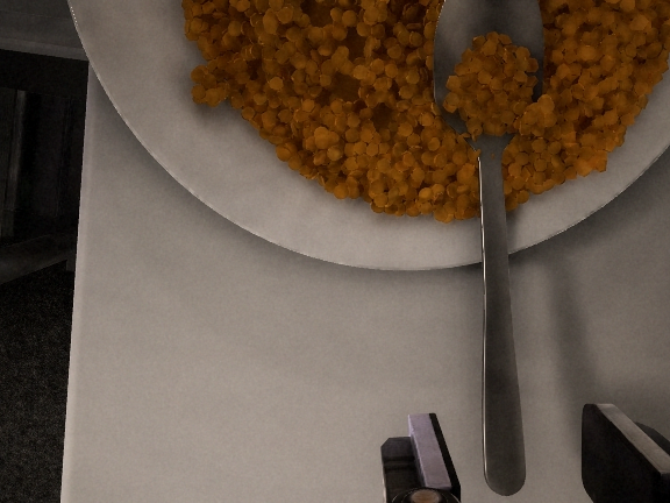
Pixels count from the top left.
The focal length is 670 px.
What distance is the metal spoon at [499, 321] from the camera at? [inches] 7.4 in.
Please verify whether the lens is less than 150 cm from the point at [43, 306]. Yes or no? Yes.
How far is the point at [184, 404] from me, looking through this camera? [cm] 22.0 cm.
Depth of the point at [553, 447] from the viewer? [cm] 22.1 cm.
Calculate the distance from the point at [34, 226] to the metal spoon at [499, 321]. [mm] 1013 mm.
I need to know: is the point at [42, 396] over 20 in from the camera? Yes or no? Yes.
